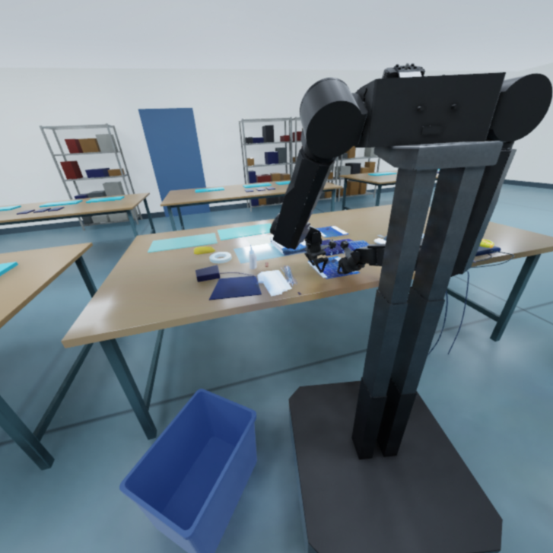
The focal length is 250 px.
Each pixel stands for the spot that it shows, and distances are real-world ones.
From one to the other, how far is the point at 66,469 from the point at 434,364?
6.840 feet

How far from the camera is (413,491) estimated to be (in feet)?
2.759

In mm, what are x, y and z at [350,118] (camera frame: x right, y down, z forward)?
(148, -321, 509)

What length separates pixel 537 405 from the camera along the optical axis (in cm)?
134.5

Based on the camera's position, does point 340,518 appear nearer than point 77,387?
Yes

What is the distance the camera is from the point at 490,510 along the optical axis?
0.793 meters

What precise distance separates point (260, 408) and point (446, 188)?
1.342 meters

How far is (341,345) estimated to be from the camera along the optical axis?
179.7cm

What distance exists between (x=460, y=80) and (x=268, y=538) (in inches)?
58.31

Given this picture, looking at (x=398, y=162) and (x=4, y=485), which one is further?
(x=4, y=485)

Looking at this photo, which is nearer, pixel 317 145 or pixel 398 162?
pixel 398 162

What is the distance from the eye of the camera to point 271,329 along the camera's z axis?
198.7 centimetres

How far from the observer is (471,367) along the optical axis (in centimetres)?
158.3

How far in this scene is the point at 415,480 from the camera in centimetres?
86.9

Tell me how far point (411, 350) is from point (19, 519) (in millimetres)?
1660

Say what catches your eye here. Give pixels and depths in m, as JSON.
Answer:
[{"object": "translucent blue sheet", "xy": [262, 251], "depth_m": 1.464}, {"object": "cyan sheet", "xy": [178, 244], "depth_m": 1.633}]

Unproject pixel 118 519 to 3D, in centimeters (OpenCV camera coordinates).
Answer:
(-64.1, 97.9, 98.9)

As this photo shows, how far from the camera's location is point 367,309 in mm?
2164
